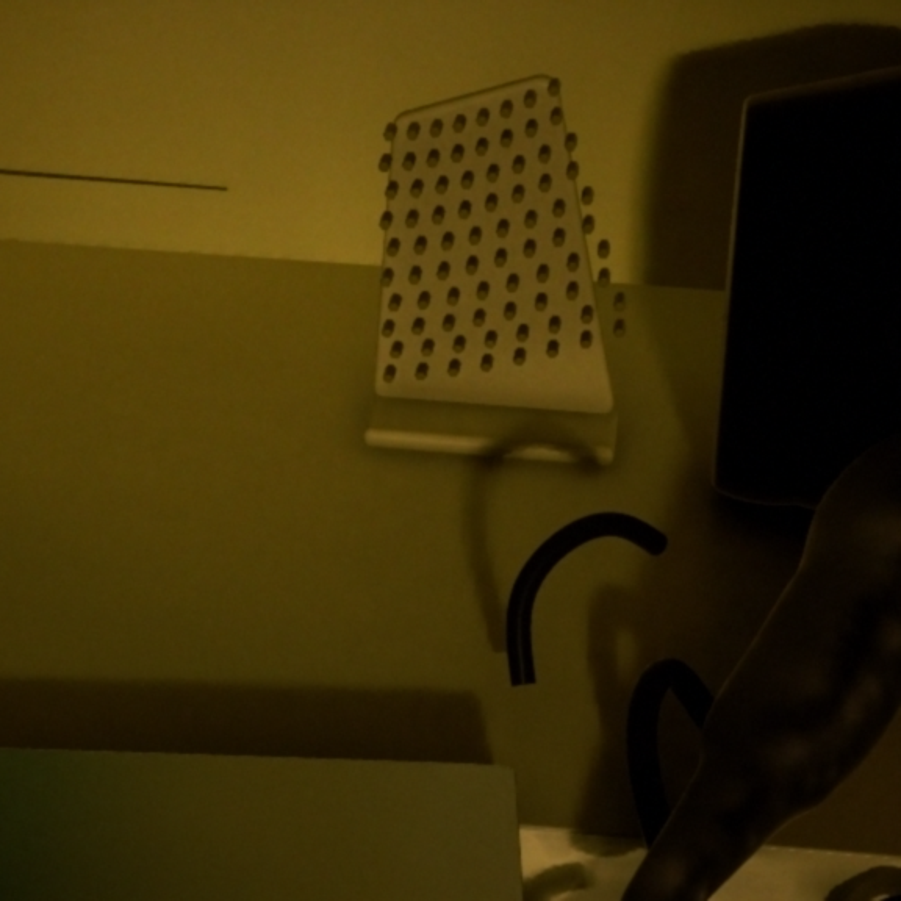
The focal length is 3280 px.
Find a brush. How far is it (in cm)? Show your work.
Pixel: (466, 235)
Endpoints: (488, 456), (510, 81)
Apparent size = sqrt((510 - 488)**2 + (456 - 81)**2) = 376 px
Real size ~ 8.4 cm
Depth = focal length * real size / apparent size = 3280 * 8.4 / 376 = 73.3 cm
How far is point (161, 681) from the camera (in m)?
0.64
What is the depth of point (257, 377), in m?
0.78
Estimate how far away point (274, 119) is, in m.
0.84
